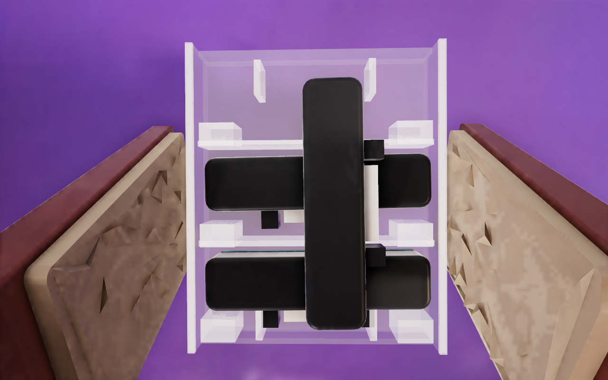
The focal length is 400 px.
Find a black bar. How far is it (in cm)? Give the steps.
Location: (335, 225)
Edge pixels: (342, 77), (346, 330)
Size in pixels = √((346 − 342)² + (330 − 77)²) = 253 px
True size ≈ 3.9 cm
Distance from the camera = focal length × true size / size in pixels = 400 × 3.9 / 253 = 6.2 cm
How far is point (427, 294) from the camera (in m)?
0.068
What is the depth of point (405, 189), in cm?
6.8
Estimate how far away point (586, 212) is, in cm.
3.9
